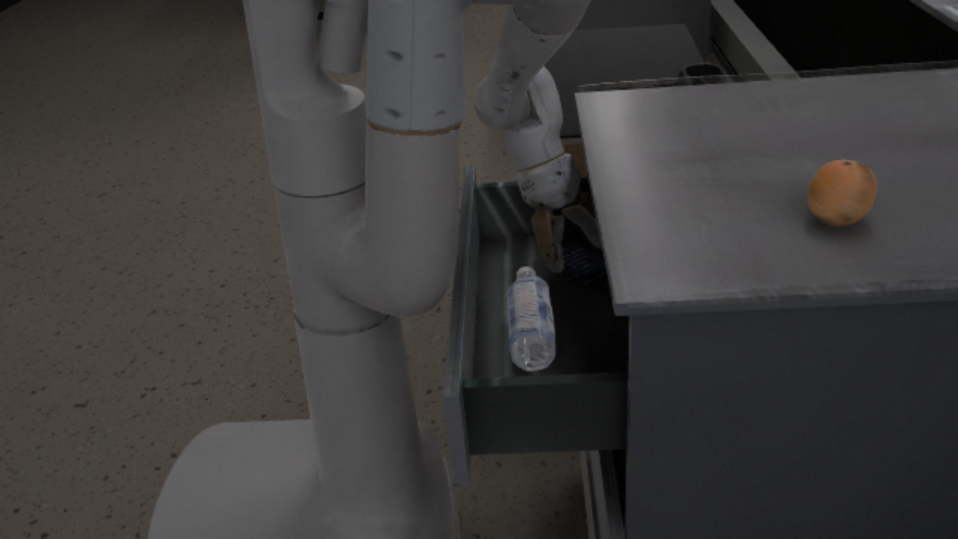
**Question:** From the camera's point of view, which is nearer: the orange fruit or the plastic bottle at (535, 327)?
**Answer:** the orange fruit

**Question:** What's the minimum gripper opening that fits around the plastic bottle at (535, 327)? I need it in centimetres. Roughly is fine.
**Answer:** about 6 centimeters

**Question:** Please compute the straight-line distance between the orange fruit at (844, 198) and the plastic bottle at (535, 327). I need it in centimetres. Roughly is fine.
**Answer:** about 41 centimeters

